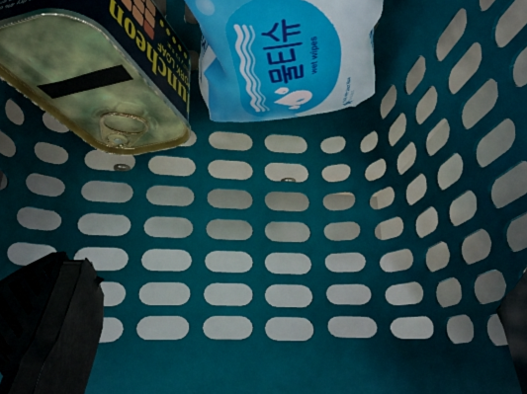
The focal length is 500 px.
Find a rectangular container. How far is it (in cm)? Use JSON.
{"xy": [89, 55], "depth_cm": 20.1}
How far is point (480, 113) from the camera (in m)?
0.31
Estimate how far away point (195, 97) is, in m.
0.30
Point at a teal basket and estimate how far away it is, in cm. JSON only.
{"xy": [429, 368], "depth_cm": 25.0}
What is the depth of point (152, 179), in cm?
28.4
